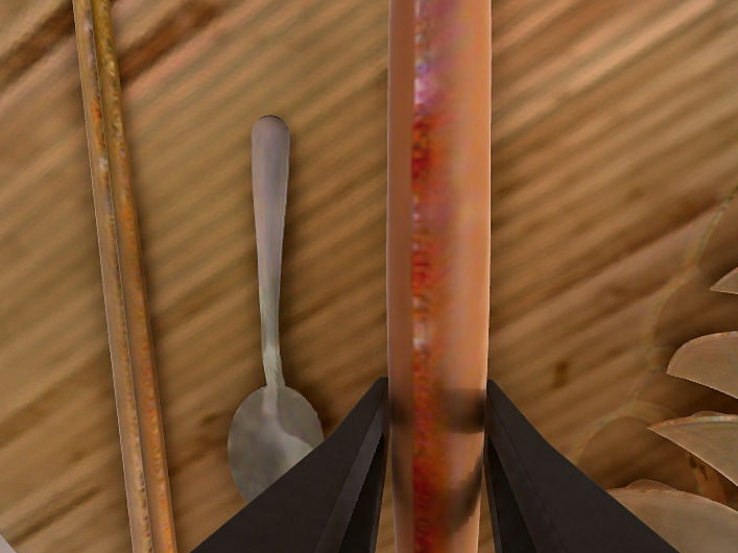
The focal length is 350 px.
Next, the distance between the wooden chopsticks @ <135, 462> and the metal spoon @ <294, 425>. [centimetres] Leave out the unit. 5.9
Next, the distance between point <143, 120> and the wooden chopstick @ <113, 87>. [centimetres] Leave out the unit. 1.2
Next, the distance between point <138, 481> and point <18, 51>. [centimetres] Leave out the unit. 15.3
Next, the distance between point <585, 87> and point <469, 314>. [centimetres] Leave out the unit. 8.3
Next, the distance between point <736, 439> and point <382, 248>. [centimetres] Leave out the unit. 12.0
Estimate how far from the lens the wooden chopstick @ <113, 87> is. [centimetres] Leave out the unit. 12.4
